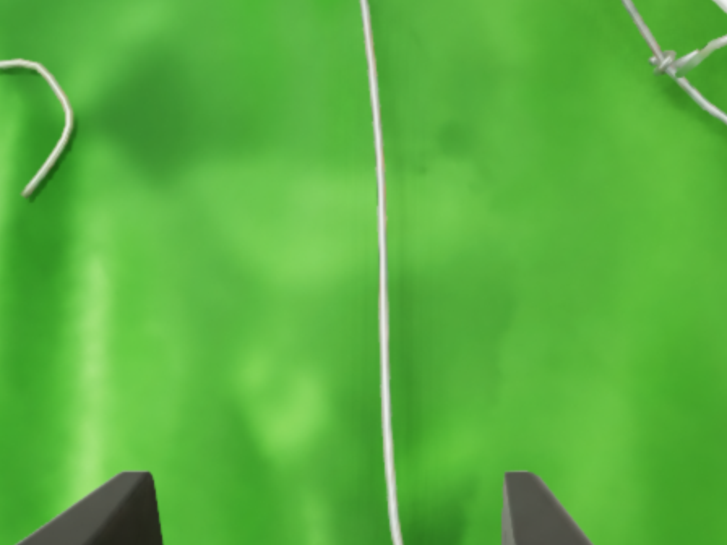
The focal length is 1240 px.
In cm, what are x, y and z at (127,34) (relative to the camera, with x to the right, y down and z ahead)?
(-4.0, -4.0, 21.3)

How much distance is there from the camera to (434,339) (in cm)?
18.6

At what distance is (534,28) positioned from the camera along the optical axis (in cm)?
19.8

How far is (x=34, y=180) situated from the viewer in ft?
0.68

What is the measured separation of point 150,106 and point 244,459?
62mm

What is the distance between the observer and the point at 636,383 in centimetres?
17.7

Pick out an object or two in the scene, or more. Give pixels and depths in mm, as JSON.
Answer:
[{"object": "loose thin wire", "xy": [385, 399], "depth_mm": 176}]

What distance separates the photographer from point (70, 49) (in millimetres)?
214

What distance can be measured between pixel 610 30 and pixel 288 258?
6.3 cm

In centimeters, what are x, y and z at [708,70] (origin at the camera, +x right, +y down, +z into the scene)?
(5.4, -3.2, 19.0)

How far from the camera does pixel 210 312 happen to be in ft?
0.64

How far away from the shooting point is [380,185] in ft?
0.61

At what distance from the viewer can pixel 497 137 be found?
0.635 feet
